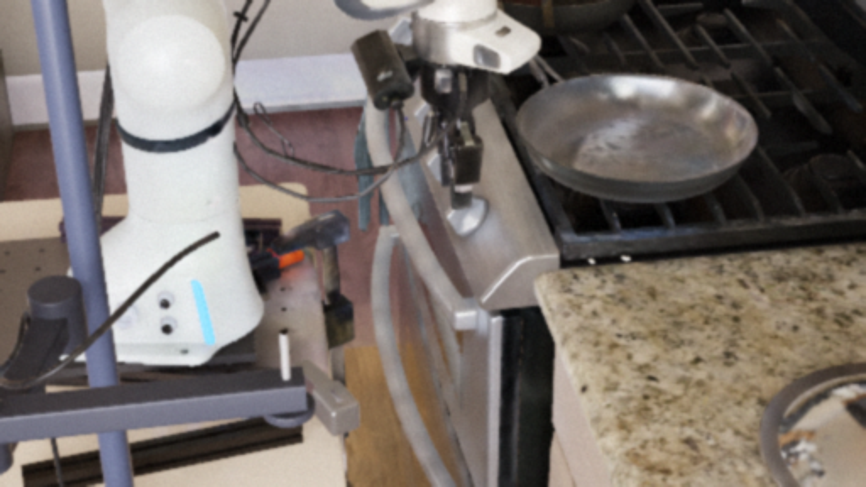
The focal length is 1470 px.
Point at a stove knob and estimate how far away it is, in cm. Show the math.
Pixel: (467, 217)
Edges: (452, 226), (488, 202)
Size in pixels = sqrt((488 - 452)^2 + (226 - 202)^2) = 43 px
Physical size: about 4.9 cm
Depth = focal length * physical size / size in pixels = 1470 * 4.9 / 43 = 167.5 cm
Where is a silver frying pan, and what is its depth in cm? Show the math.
Pixel: (682, 129)
Edges: (516, 117), (747, 156)
Size in pixels = sqrt((747 - 516)^2 + (156 - 117)^2) = 234 px
Physical size: about 26.4 cm
Depth = focal length * physical size / size in pixels = 1470 * 26.4 / 234 = 165.8 cm
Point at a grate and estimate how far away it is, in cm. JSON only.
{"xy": [745, 230], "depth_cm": 156.5}
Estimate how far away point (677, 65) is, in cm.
204.4
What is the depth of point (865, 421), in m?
1.261
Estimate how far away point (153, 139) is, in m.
1.366
